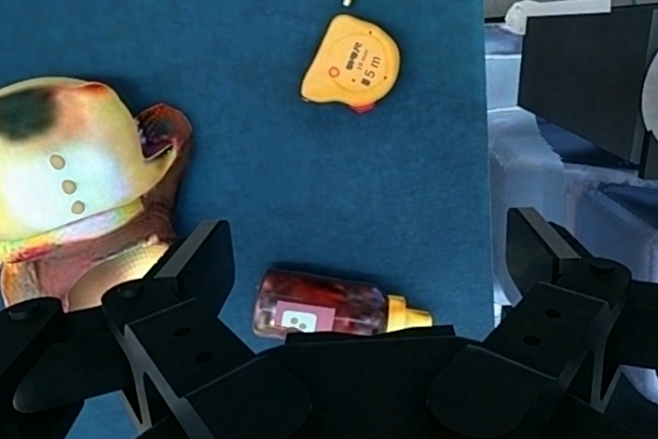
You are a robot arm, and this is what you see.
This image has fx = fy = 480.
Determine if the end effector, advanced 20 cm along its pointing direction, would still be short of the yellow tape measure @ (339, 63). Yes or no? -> yes
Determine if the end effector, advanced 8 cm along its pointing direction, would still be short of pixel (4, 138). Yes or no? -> yes
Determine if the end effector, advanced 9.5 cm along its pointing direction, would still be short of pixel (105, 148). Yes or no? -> yes
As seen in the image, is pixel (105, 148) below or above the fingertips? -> Pixel (105, 148) appears above the fingertips in the image.
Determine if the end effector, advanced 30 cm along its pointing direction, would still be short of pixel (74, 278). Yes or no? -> no
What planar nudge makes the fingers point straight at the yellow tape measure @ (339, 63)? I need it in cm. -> Needs 2.2 cm left and 3.7 cm up to point at the yellow tape measure @ (339, 63).
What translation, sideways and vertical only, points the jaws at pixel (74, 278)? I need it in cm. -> 21.4 cm left and 11.0 cm down to line up with pixel (74, 278).
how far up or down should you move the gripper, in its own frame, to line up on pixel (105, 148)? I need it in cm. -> The up/down offset of pixel (105, 148) from the tool axis, in the gripper's frame, is 1.9 cm down.
